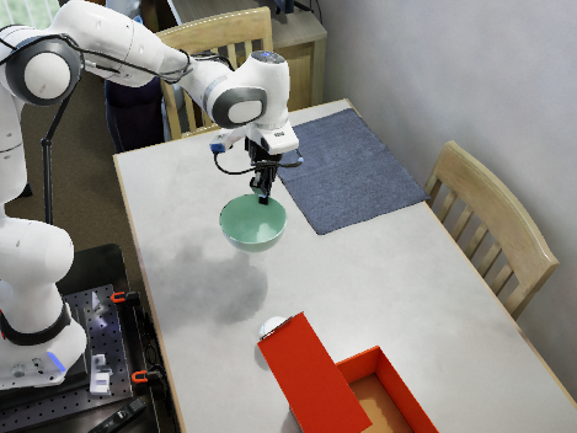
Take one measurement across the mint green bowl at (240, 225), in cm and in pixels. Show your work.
Real size ~ 15.5 cm
Opposite edges: (219, 216), (285, 229)
Apparent size = sqrt((285 - 219)**2 + (229 - 216)**2) = 67 px
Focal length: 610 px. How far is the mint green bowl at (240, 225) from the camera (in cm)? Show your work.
Depth = focal length * real size / apparent size = 610 * 15.5 / 67 = 141.1 cm
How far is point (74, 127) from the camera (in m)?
3.158
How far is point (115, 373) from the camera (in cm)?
129.0
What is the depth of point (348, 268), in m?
1.450
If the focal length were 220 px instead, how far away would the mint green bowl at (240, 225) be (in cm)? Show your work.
Depth = focal length * real size / apparent size = 220 * 15.5 / 67 = 50.9 cm
